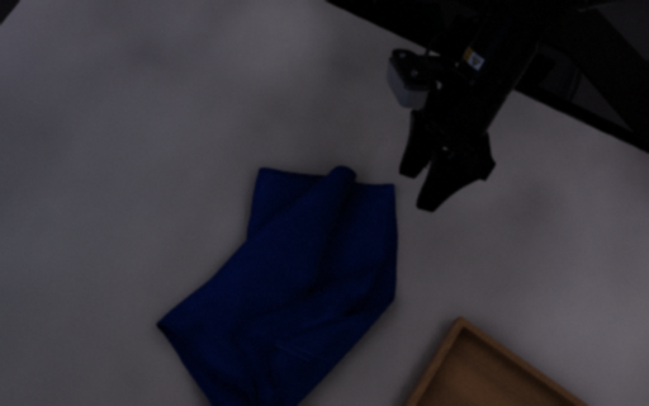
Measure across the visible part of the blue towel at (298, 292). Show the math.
Real span ≈ 16.6 cm
Opposite edges: (237, 251), (363, 335)
Span in pixels = √((363 − 237)² + (335 − 251)²) = 151 px
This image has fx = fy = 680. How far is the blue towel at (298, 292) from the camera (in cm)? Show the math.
Depth = focal length × real span / span in pixels = 680 × 16.6 / 151 = 74.8 cm
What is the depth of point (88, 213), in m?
0.76
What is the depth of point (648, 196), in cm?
87.1
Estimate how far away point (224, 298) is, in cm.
71.8
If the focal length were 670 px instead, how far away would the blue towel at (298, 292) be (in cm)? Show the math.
Depth = focal length × real span / span in pixels = 670 × 16.6 / 151 = 73.7 cm
